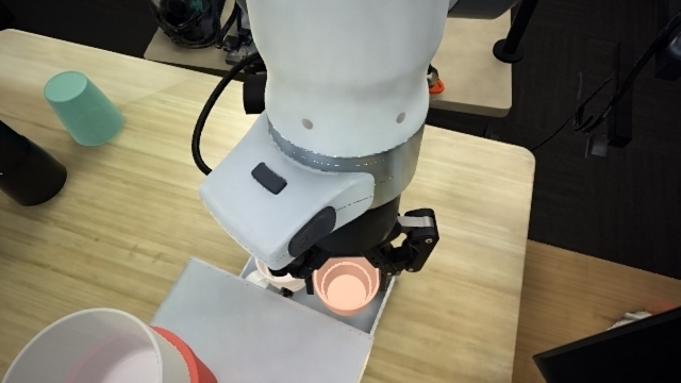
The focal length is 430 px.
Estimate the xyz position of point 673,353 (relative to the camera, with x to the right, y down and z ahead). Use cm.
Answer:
(20.8, 10.2, 26.6)

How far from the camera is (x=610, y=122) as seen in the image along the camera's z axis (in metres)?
0.547

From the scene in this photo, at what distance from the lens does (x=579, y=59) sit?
1.902 metres

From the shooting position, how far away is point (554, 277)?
68.5 cm

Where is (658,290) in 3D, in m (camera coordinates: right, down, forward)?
(0.502, 0.157, 0.672)

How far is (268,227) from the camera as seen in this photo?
0.680 feet

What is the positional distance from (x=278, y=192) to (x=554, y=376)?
0.355m

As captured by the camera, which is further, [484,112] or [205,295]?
[484,112]

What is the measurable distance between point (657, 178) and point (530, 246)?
1253mm

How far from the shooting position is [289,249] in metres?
0.210

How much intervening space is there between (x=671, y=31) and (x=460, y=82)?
0.393 meters

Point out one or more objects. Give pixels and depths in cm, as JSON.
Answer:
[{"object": "teal cup", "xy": [97, 125], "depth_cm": 59.1}]

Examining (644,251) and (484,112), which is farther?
(644,251)

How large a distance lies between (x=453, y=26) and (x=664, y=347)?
0.733m

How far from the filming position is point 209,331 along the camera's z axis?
0.326 meters

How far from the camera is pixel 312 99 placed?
18.5cm

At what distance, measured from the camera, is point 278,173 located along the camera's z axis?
219 mm
